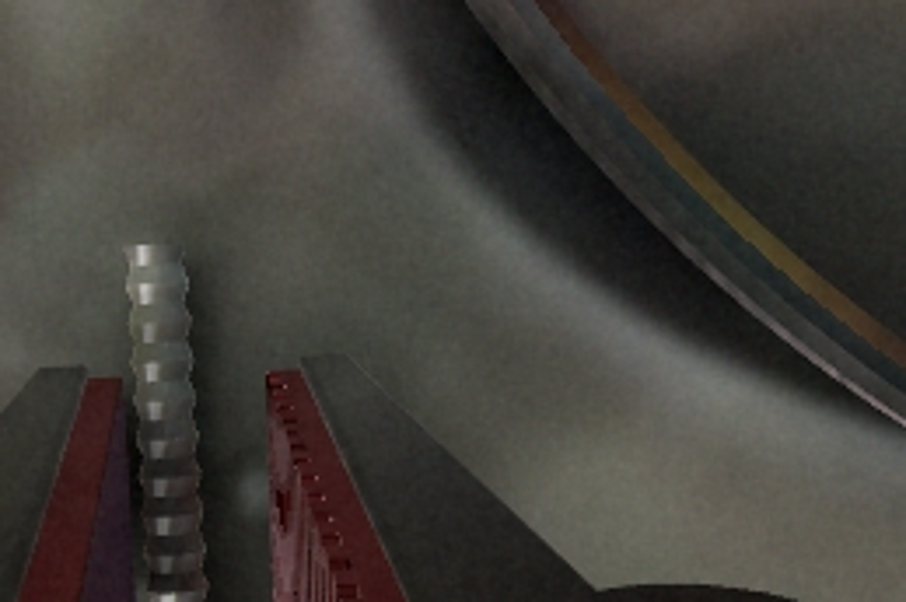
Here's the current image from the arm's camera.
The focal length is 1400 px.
How far sideways must you move the gripper to be aligned with the spot at (x=99, y=330)? Report lengths in cm.
0.9 cm left
How far forward along the approach axis does the spot at (x=99, y=330) sit relative to the gripper's fingertips? Report lengths in cm.
0.8 cm
the 3d offset from hand to the spot at (x=239, y=526) in hand frame
Report lengths in cm.
0.4 cm right; 0.4 cm down; 0.5 cm forward
Q: Based on the wrist camera image, which vertical direction must the end effector shift to point directly at the spot at (x=99, y=330)?
A: down
B: up
B: up
